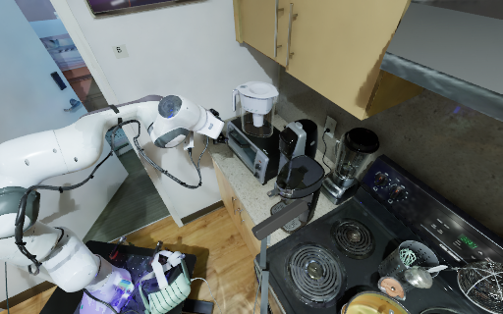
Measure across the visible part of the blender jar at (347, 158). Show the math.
Physical span ~ 15.8 cm
Edges: (335, 146), (360, 170)
Span in pixels = sqrt((360 - 335)**2 + (170 - 146)**2) = 35 px
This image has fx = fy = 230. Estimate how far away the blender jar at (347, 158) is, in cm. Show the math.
Distance = focal length * physical span / span in pixels = 230 * 15.8 / 35 = 103.8 cm
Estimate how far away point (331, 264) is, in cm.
90.4
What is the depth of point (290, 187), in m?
0.866
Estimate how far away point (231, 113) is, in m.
1.533
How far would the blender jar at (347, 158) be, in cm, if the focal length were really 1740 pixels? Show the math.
Distance = focal length * physical span / span in pixels = 1740 * 15.8 / 35 = 785.5 cm
